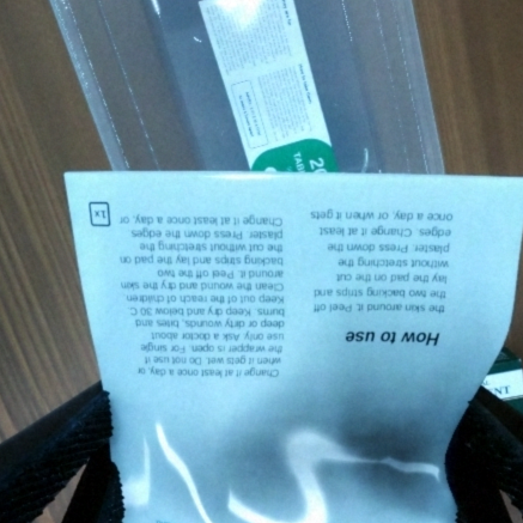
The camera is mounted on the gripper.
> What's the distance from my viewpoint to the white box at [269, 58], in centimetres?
About 22.6 centimeters.
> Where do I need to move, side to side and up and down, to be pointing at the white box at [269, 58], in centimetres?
Left by 1.7 centimeters, up by 6.7 centimeters.
